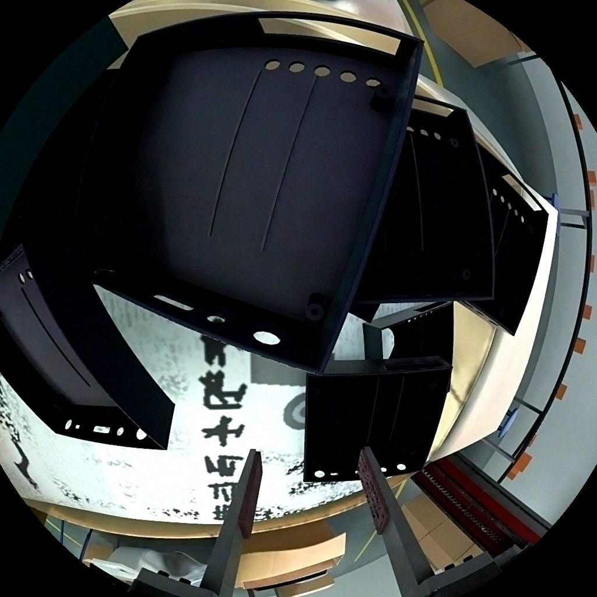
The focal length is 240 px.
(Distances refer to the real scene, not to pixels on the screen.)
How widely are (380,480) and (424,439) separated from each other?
4.07 inches

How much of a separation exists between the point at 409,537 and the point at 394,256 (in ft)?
0.43

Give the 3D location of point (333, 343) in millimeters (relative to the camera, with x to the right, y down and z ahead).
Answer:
(9, 12, 59)

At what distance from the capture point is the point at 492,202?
0.409ft

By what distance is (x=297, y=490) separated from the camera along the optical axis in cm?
18.0

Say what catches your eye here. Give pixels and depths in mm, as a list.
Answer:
- black housing [408,401]: 167 mm

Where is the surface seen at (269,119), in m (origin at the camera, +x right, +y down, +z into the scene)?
(-0.010, -0.062, 0.064)

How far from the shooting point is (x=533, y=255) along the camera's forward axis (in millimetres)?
113

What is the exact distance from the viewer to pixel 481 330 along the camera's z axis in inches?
8.12

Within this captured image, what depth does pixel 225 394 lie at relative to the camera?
149mm

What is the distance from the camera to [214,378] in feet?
0.48

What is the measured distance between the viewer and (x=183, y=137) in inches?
2.71

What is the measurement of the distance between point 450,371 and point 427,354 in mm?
91

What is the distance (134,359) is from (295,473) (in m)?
0.18

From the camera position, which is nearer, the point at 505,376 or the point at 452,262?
the point at 452,262

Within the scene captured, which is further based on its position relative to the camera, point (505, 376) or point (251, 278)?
point (505, 376)

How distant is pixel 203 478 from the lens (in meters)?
0.15
